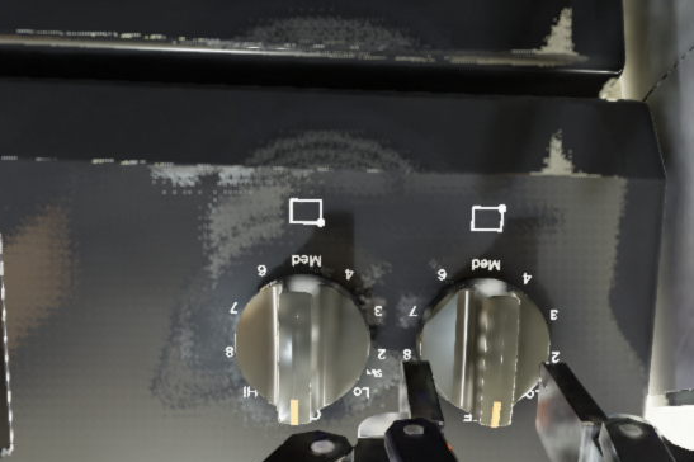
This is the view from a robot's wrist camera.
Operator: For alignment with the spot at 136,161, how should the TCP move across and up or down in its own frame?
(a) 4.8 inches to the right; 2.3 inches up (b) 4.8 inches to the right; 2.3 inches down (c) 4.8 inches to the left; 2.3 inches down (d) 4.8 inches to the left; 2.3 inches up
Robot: (d)
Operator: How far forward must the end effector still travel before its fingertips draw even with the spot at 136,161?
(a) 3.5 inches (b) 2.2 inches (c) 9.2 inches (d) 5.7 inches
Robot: (a)
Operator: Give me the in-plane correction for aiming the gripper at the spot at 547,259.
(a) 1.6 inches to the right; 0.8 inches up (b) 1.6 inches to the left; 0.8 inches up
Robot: (a)
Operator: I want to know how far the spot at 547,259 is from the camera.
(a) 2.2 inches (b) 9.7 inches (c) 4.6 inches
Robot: (b)
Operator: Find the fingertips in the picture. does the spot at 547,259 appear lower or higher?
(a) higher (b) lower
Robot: (a)
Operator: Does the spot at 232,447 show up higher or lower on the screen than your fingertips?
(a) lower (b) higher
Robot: (a)
